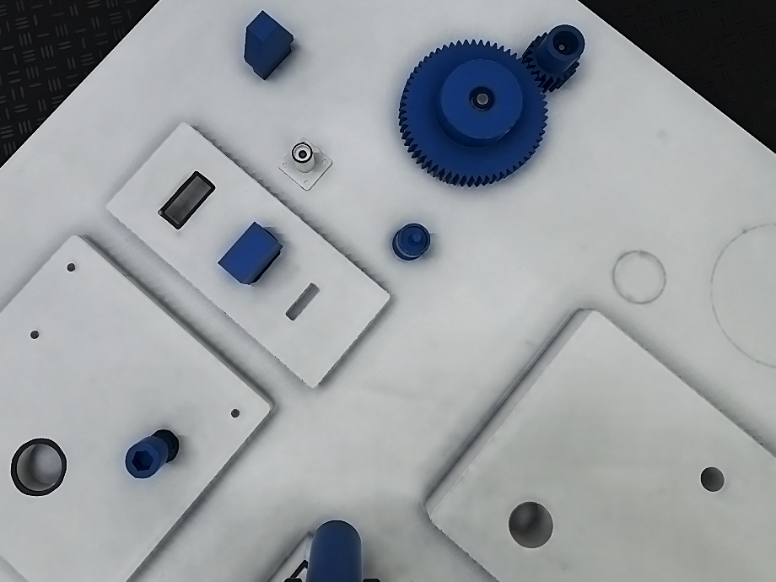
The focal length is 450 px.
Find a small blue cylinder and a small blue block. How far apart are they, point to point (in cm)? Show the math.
Small blue cylinder: at (148, 456), depth ~ 16.6 cm
Small blue block: at (260, 52), depth ~ 18.3 cm
Offset in the image plane ~ 16.0 cm
Depth offset = 18.3 - 16.6 = 1.7 cm
Distance = sqrt(offset in the image plane**2 + depth offset**2) = sqrt(16.0**2 + 1.7**2) = 16.1 cm
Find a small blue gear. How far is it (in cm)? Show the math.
Position in the image: (550, 67)
Opposite edges: (536, 37), (573, 74)
Apparent span = sqrt((573 - 536)**2 + (74 - 37)**2) = 52 px
Real span ~ 2.2 cm
Distance from the camera = focal length * real span / apparent span = 450 * 2.2 / 52 = 19.0 cm
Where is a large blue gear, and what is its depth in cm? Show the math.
Position in the image: (453, 151)
Opposite edges: (402, 92), (543, 134)
Apparent span = sqrt((543 - 402)**2 + (134 - 92)**2) = 147 px
Real span ~ 6.2 cm
Distance from the camera = focal length * real span / apparent span = 450 * 6.2 / 147 = 19.0 cm
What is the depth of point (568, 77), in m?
0.193
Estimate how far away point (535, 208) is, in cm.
19.8
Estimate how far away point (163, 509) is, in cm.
17.8
